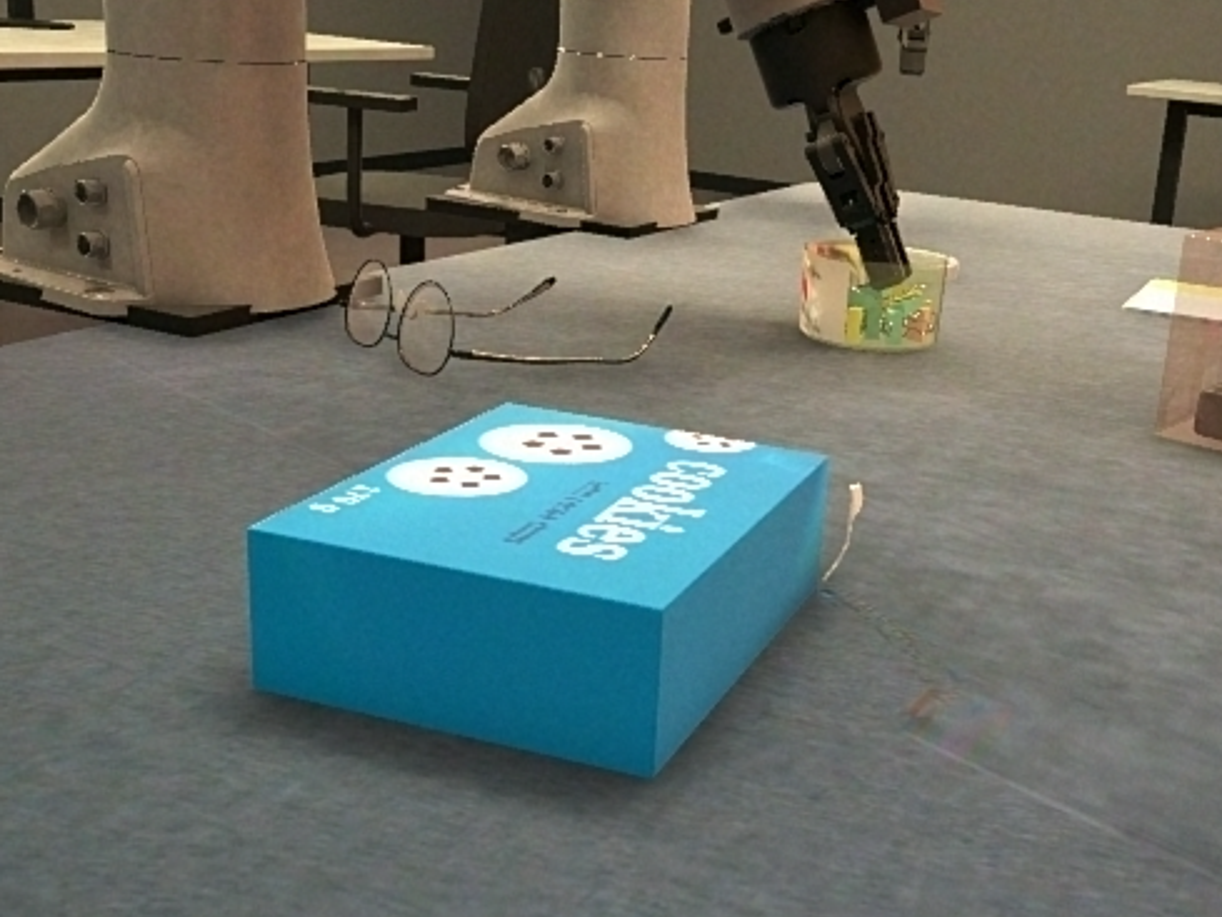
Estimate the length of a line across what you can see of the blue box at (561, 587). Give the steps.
Real size: about 17.6 cm
Edge pixels: (247, 535), (784, 624)
Size in the image = sqrt((784 - 247)^2 + (624 - 535)^2) = 544 px
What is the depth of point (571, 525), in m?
0.487
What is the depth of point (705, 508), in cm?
51.3
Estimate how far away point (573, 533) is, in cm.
48.1
